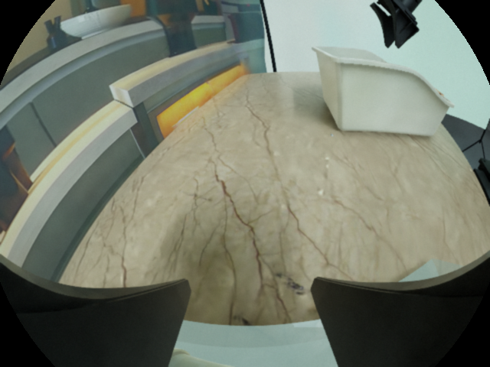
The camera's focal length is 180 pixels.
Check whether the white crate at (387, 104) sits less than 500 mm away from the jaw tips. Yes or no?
Yes
